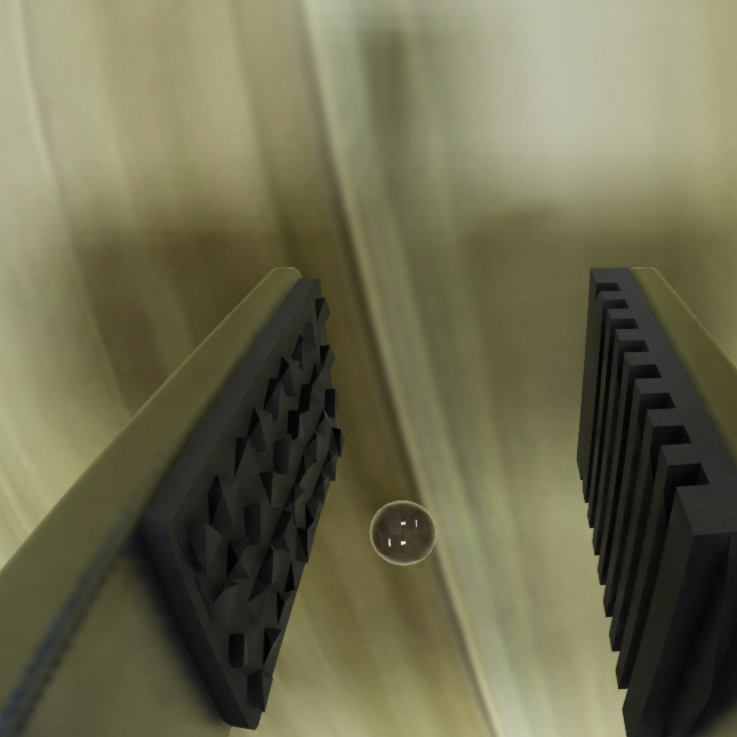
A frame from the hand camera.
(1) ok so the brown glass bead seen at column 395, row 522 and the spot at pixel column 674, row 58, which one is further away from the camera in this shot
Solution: The brown glass bead seen at column 395, row 522
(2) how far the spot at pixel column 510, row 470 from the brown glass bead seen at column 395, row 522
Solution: 2.8 cm
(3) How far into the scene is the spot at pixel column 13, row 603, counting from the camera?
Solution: 2.9 cm
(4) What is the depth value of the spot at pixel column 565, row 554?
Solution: 15.1 cm
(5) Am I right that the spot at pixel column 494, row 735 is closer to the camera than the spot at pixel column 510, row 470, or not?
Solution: No
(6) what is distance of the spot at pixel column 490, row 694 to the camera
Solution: 17.8 cm
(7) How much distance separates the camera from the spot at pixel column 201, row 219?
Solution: 12.5 cm
